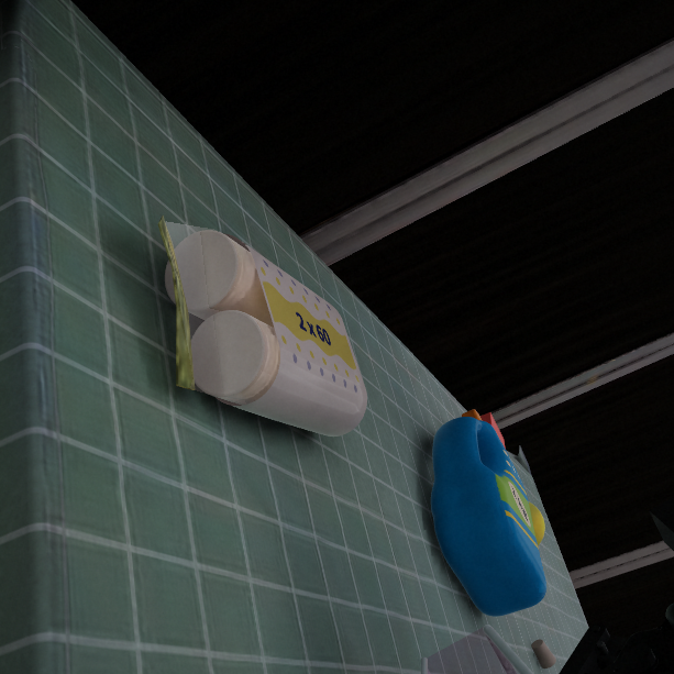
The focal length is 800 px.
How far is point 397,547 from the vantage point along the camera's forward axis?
2.085ft

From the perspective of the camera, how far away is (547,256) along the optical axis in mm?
1486

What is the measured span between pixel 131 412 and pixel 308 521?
172 millimetres

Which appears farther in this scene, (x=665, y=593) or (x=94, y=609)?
(x=665, y=593)

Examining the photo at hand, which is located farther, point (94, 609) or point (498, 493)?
point (498, 493)

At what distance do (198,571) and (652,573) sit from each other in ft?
5.635

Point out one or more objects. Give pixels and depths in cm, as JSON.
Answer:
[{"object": "blue detergent bottle", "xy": [473, 543], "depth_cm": 71.9}]

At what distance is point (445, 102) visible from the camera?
3.073ft

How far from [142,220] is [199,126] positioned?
0.512 meters

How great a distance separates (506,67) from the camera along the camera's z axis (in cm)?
91.5

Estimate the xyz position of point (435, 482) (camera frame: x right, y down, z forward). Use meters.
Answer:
(0.096, 0.141, 0.780)

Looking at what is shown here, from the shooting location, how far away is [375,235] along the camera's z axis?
40.97 inches

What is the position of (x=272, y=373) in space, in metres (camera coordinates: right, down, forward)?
(-0.035, 0.019, 0.428)

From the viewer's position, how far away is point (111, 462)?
0.335 metres

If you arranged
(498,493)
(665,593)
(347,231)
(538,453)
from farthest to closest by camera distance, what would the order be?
(665,593) > (538,453) > (347,231) > (498,493)

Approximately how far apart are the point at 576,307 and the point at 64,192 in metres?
1.254

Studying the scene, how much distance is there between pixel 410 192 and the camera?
100.0cm

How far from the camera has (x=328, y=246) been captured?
1.043m
